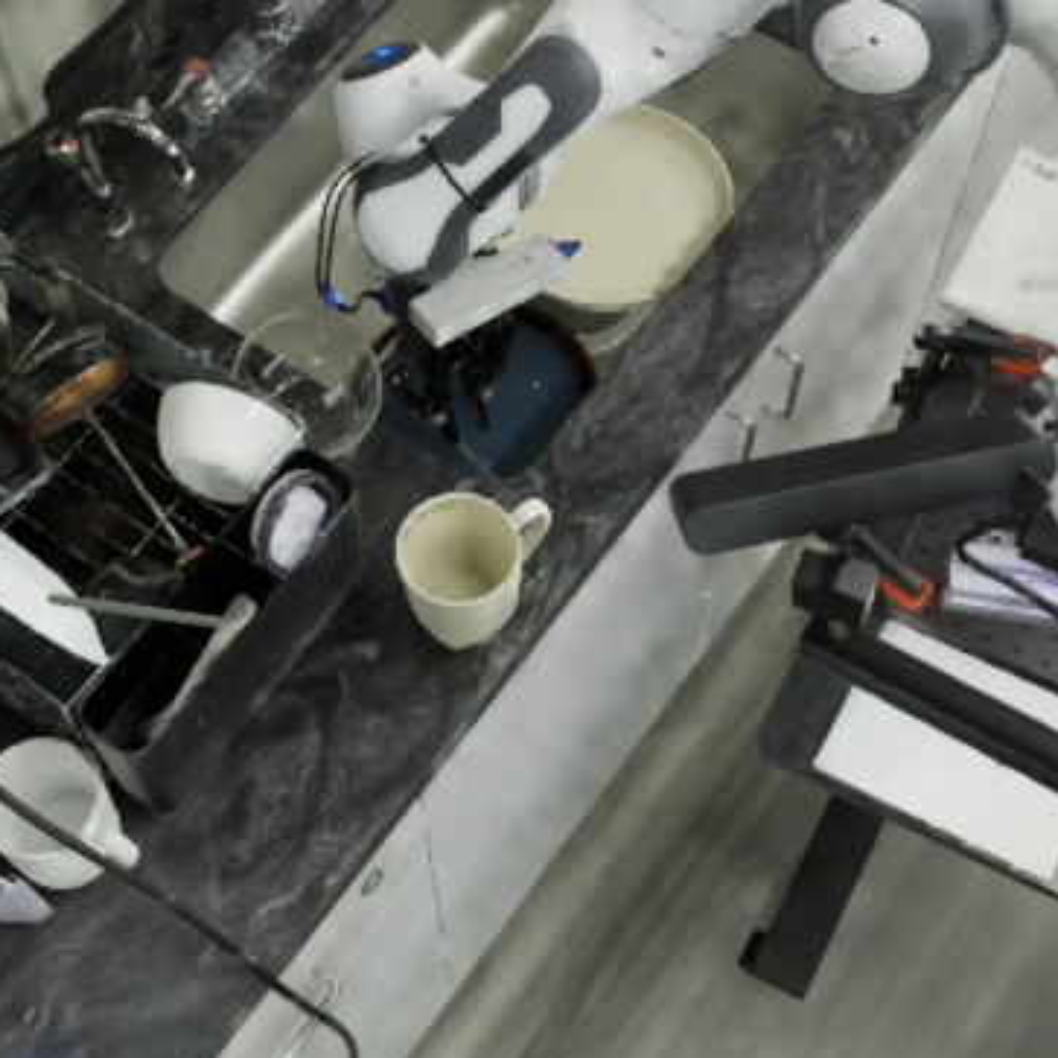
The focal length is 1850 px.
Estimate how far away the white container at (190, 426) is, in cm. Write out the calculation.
True size ≈ 9.1 cm
Edges: (160, 413), (267, 466)
Size in the image = √((267 − 160)² + (466 − 413)²) = 119 px
Distance = focal length × true size / size in the image = 1850 × 9.1 / 119 = 141.5 cm
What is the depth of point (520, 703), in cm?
157.6
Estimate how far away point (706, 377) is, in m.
1.530
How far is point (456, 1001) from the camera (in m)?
2.189
